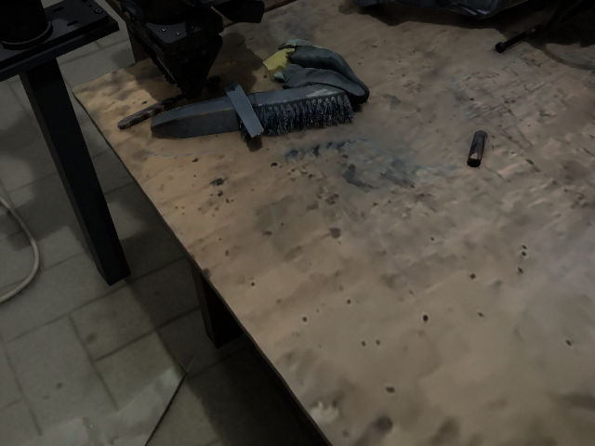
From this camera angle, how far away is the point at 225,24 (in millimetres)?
1289

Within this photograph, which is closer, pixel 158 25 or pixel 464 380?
pixel 464 380

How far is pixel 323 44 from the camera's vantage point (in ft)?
2.875

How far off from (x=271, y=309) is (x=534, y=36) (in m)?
0.490

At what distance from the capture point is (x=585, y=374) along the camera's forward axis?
22.72 inches

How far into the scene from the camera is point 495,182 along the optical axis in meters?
0.717

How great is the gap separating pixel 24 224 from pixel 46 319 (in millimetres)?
217

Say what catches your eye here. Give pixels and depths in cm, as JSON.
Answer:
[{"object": "small brown wire brush", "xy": [148, 114], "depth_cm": 79.2}, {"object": "metal strip", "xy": [242, 111], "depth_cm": 75.6}, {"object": "dark grey hollow cylinder", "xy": [474, 154], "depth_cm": 72.4}, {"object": "crumpled dark grey fabric", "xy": [329, 68], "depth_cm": 81.2}, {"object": "off-white cord", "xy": [14, 291], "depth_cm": 123.2}, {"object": "large grey wire brush", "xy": [268, 109], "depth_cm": 76.9}]

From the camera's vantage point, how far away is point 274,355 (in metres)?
0.599

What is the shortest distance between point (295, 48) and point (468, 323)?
0.418 meters

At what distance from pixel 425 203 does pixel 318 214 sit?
0.104m

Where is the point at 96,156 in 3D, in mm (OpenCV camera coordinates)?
(-402, -133, 1457)

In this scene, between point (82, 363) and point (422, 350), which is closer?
point (422, 350)

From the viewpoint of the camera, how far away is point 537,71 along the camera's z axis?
2.717 ft

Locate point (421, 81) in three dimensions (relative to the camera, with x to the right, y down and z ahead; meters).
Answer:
(0.140, -0.160, 0.824)

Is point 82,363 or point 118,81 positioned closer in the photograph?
point 118,81

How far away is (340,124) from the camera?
780 mm

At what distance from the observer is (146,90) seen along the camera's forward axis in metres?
0.830
